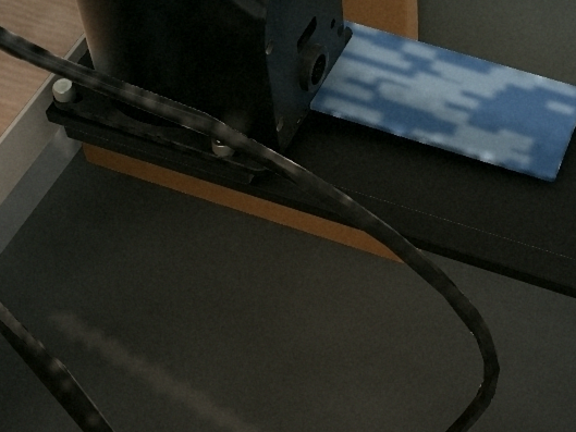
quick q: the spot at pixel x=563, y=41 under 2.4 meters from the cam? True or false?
true
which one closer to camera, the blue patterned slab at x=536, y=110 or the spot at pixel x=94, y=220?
the blue patterned slab at x=536, y=110
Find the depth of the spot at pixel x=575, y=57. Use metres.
1.12 meters
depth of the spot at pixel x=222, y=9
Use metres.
0.46 meters
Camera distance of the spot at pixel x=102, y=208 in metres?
1.45 meters
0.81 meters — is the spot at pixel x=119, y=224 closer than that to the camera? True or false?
false
